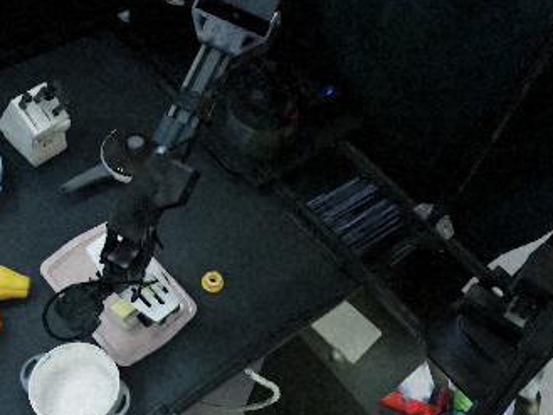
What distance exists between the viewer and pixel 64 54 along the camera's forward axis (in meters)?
1.24

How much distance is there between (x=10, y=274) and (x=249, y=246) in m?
0.38

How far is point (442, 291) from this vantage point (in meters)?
1.27

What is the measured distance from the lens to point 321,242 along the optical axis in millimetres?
1080

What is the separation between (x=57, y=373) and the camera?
0.87 meters

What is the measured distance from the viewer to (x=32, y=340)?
0.89 metres

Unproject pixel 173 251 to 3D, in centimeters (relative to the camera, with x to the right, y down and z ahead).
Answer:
(-16.7, 7.1, 101.9)

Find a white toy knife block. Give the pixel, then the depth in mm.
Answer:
(27,133), 993 mm

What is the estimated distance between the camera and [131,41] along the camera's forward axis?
1.27 meters

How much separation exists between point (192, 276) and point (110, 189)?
219 mm

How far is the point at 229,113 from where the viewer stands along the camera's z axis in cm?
109.1

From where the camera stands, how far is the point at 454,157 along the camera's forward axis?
1.06 m

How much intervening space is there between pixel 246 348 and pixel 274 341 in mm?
46

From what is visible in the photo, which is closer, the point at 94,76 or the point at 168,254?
the point at 168,254

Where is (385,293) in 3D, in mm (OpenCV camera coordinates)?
(173, 137, 1027)

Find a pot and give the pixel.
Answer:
(84,372)

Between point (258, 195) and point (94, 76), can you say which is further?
point (94, 76)

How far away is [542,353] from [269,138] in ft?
1.88

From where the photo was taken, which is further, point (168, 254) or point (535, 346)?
point (168, 254)
